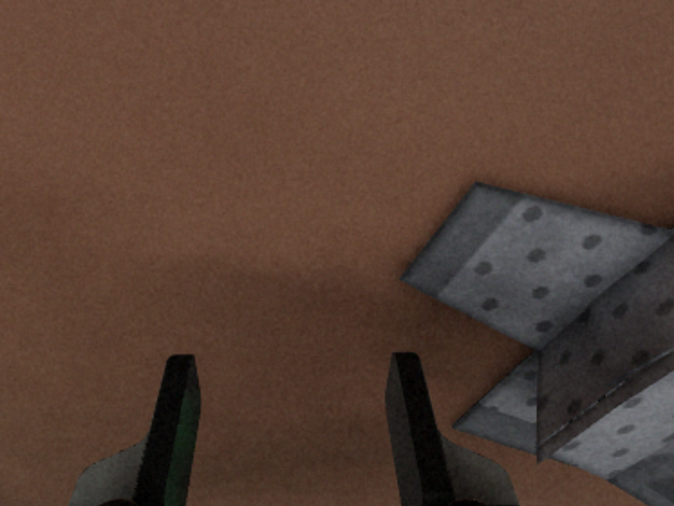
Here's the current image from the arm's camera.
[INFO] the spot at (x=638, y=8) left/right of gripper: Right.
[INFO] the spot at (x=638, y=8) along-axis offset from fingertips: 4.6 inches.
